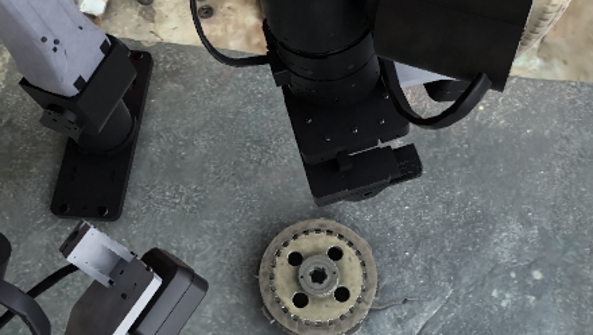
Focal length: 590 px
How much further from the camera does pixel (348,238) appear to be than pixel (348,133)? (Unit: centimeters) Round it. Number only.
Answer: 24
Distance of the round metal clutch component at (317,224) from the lens? (Unit: centimeters) Round it. Number only.
Answer: 57
Guess how far pixel (237,228) is from the lens. (Unit: centimeters) Round it. Number only.
Answer: 60
Pixel (500,101) is how far from the camera? (Unit: centimeters) Round it. Number only.
Answer: 65
Give me the depth of pixel (356,192). (Unit: centimeters) Round it. Number only.
Answer: 34
I'm trying to figure out if pixel (460,101) or pixel (54,20) is closer to the camera. Which?
Answer: pixel (460,101)
How far is pixel (348,133) from the round metal clutch component at (317,224)? (Unit: centimeters) Round it. Number only.
Answer: 25
